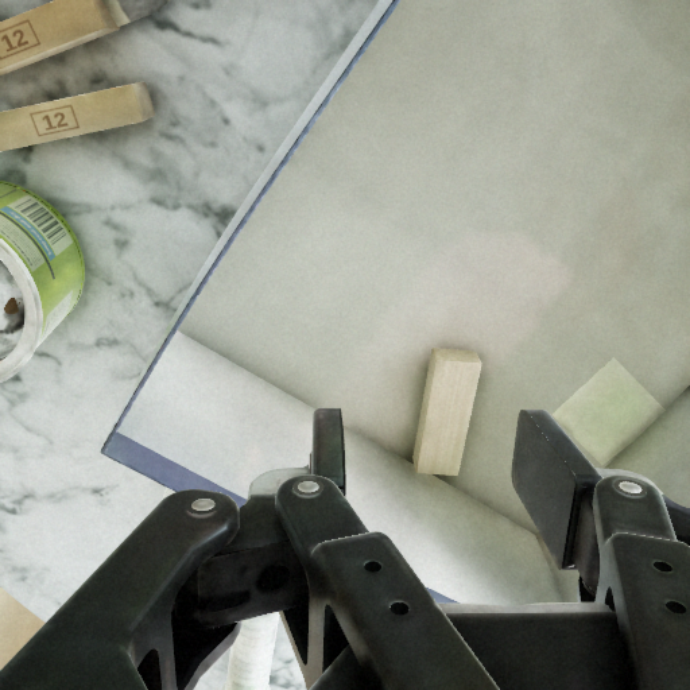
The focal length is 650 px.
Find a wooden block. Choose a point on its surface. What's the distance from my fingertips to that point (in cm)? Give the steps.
Where the fingertips would meet: at (426, 438), depth ≈ 16.9 cm
Wooden block: at (453, 418), depth ≈ 36.0 cm
Ahead = object depth - fingertip depth = 36.0 - 16.9 = 19.1 cm
Right of the fingertips ≈ 3.9 cm
Down from the fingertips ≈ 1.6 cm
Total distance = sqrt(ahead^2 + right^2 + down^2) = sqrt(19.1^2 + 3.9^2 + 1.6^2) = 19.6 cm
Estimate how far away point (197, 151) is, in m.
0.312
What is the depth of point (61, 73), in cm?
29.6
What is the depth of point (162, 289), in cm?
34.1
